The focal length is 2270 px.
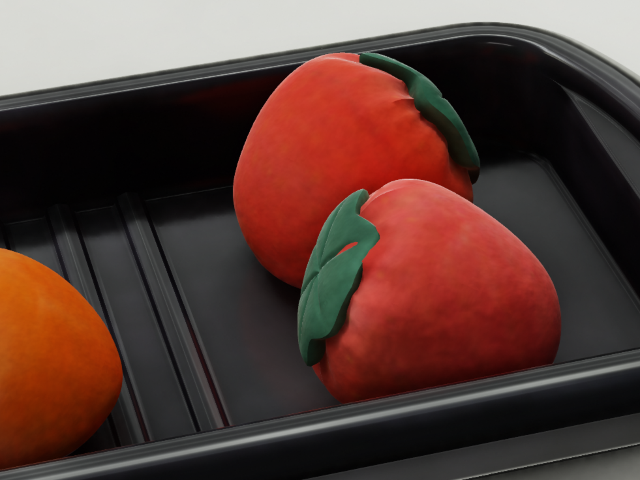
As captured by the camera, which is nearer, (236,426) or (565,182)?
(236,426)

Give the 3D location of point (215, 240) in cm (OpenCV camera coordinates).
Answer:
(-2.5, 0.0, 54.1)

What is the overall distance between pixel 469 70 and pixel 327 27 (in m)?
0.073

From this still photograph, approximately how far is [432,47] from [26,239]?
110 mm

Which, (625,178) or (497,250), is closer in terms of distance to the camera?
(497,250)

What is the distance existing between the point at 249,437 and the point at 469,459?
0.174ft

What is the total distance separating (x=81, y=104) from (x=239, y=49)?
3.40 inches

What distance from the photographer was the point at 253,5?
0.635 metres

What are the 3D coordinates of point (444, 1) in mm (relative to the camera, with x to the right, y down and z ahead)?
(35, -67, 635)

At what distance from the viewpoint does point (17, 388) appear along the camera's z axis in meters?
0.449

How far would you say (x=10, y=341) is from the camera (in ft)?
1.481

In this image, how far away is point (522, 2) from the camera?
0.634 m

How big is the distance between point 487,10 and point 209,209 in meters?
0.121

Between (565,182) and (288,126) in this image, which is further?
(565,182)

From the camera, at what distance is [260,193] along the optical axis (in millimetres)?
509

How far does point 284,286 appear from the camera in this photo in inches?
20.71

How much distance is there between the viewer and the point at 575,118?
1.786 feet

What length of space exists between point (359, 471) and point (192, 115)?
124 mm

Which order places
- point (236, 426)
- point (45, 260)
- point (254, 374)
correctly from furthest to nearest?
point (45, 260) → point (254, 374) → point (236, 426)

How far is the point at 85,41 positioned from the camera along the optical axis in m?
0.620

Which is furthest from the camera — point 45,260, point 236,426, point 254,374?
point 45,260

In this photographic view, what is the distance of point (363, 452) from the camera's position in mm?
437

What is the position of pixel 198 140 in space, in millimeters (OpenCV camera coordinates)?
(-30, -24, 552)
